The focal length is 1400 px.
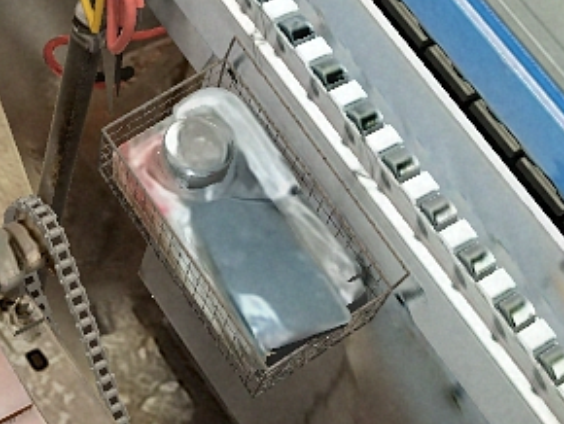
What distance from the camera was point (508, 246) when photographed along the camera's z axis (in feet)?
3.92

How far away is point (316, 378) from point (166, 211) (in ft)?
1.51

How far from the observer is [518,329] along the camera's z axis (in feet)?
3.53

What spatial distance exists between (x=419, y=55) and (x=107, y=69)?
0.35m

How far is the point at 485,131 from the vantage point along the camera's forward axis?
118.9 centimetres

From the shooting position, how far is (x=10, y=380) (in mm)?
1056

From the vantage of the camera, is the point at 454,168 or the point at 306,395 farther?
the point at 306,395

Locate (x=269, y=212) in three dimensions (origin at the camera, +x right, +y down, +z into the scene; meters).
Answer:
(-0.011, 0.001, 1.188)

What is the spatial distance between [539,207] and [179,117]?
319 millimetres

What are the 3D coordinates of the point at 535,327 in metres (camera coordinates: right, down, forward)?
(0.195, 0.089, 1.077)

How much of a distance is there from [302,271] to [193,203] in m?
0.12

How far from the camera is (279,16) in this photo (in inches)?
46.25

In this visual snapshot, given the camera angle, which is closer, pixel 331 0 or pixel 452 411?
pixel 331 0

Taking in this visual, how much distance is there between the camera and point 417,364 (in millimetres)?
1397

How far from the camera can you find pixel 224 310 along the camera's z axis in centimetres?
113.0

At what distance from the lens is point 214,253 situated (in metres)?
1.16

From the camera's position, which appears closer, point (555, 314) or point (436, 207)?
point (436, 207)
